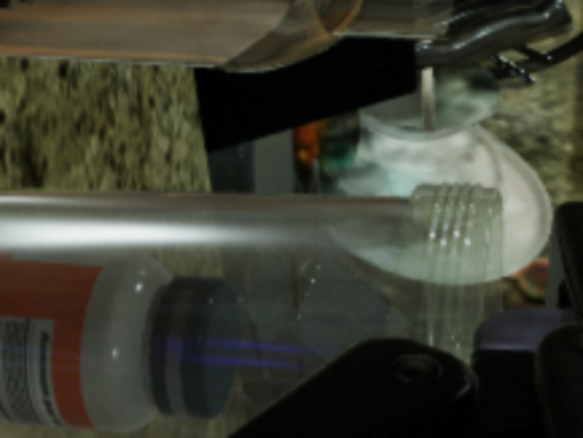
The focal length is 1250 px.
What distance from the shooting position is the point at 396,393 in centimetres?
11.6

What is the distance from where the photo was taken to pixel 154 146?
633 millimetres

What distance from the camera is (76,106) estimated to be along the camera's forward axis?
0.535 m

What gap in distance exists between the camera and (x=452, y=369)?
0.119m

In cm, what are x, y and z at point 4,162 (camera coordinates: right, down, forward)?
(-10.4, -2.1, 47.3)

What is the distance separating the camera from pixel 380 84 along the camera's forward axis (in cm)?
79.1

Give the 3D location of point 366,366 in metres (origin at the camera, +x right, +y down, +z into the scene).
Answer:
(0.007, 0.014, 0.120)

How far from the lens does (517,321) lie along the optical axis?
5.43 inches

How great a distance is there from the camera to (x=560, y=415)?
0.113 meters

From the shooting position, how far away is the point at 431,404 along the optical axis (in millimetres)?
114

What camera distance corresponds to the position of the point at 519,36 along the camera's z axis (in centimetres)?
82.0
